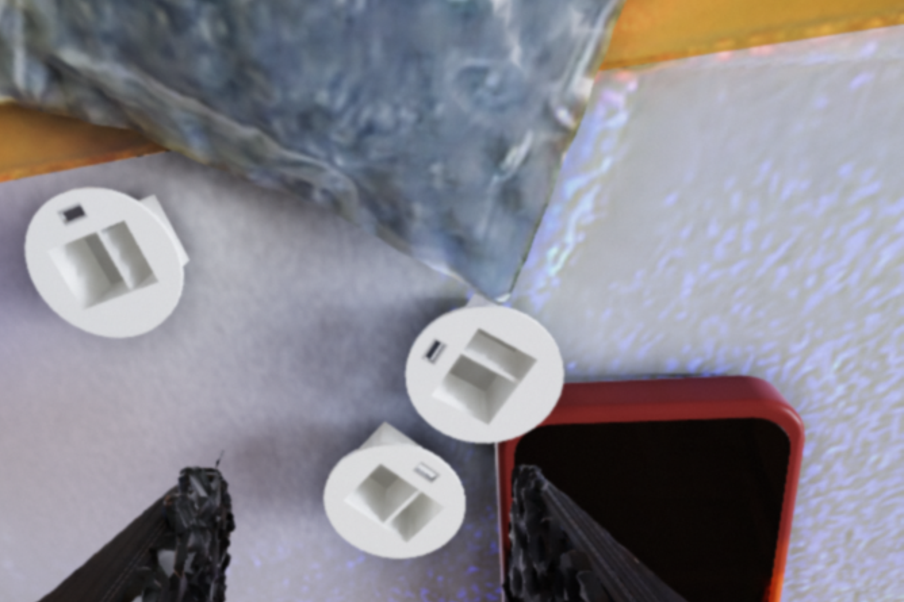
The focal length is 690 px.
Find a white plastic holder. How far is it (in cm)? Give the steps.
Position in the image: (96, 271)
Opposite edges: (25, 251), (183, 273)
Span in pixels = sqrt((183 - 25)^2 + (273 - 251)^2) = 160 px
Physical span: about 3.3 cm
Distance = focal length * physical span / span in pixels = 690 * 3.3 / 160 = 14.2 cm
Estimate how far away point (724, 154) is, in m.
0.136
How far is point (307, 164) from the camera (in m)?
0.127
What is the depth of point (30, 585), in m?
0.201
